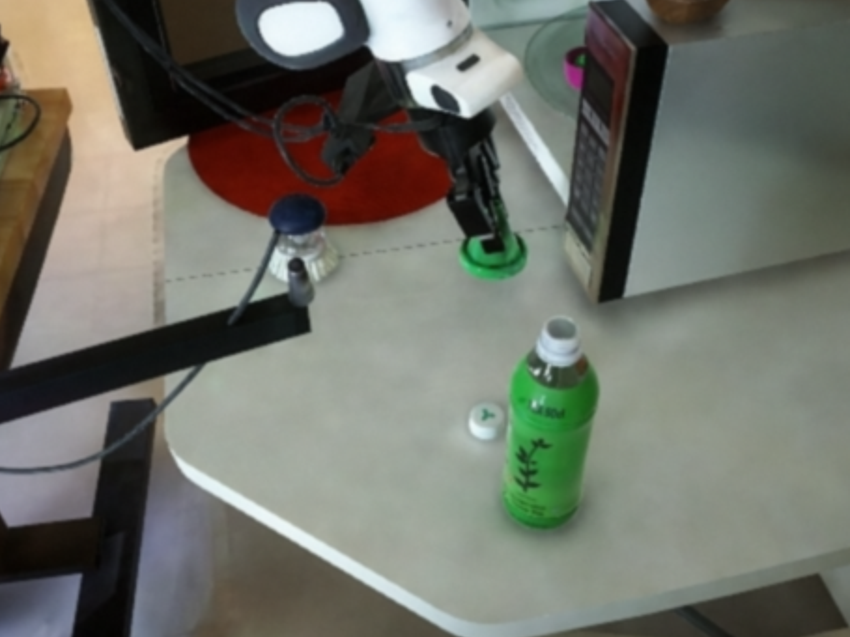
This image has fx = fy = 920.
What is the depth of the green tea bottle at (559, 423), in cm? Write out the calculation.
Actual size ≈ 6.1 cm
Opposite edges: (508, 419), (592, 426)
Apparent size = √((592 - 508)² + (426 - 419)²) = 84 px
Depth = focal length · actual size / apparent size = 920 · 6.1 / 84 = 66.8 cm
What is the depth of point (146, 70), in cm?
102.9
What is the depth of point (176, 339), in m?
0.553
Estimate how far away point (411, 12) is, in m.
0.720
